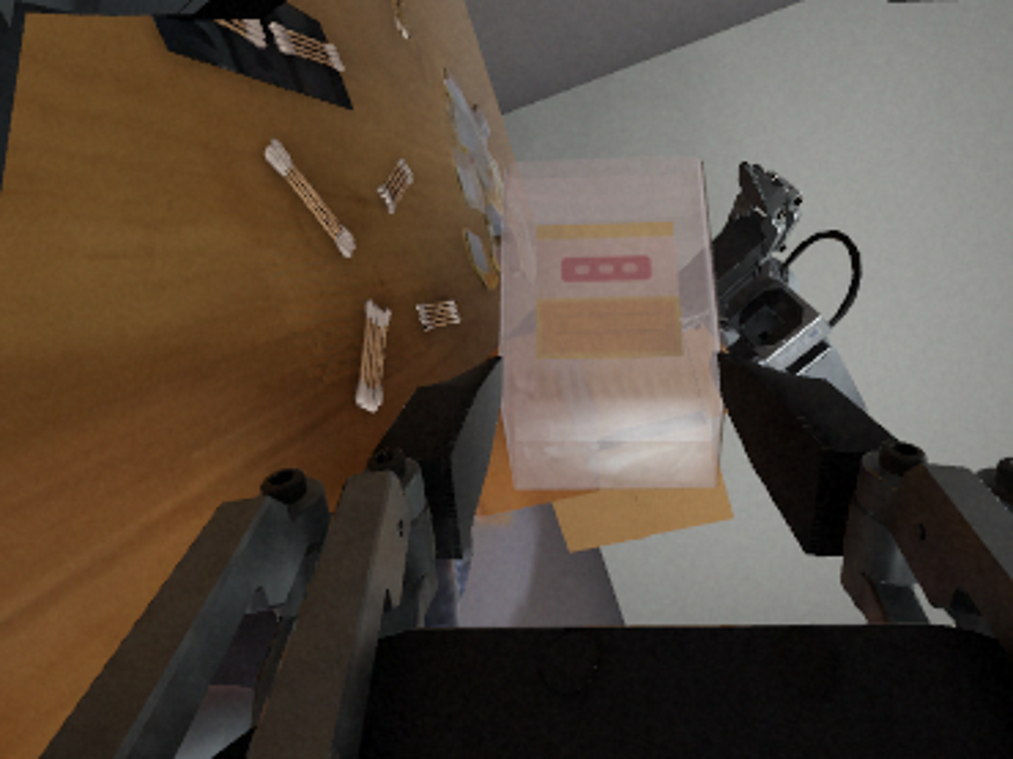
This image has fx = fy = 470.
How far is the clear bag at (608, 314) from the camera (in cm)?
13.2
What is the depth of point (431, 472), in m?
0.074
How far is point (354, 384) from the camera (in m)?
0.257
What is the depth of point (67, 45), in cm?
16.0
